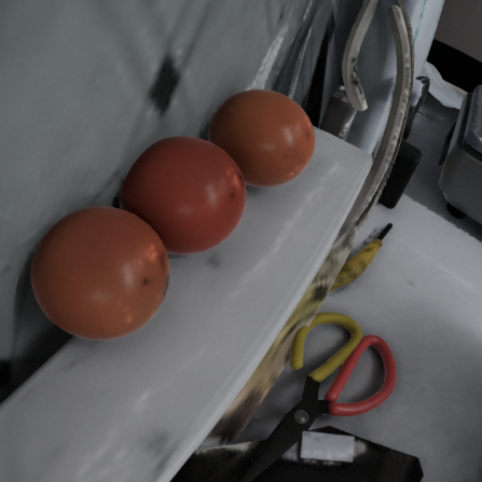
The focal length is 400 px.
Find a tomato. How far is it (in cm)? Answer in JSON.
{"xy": [202, 195], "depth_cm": 15.8}
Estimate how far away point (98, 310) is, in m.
0.126
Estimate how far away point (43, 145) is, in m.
0.120
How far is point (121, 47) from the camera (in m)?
0.128
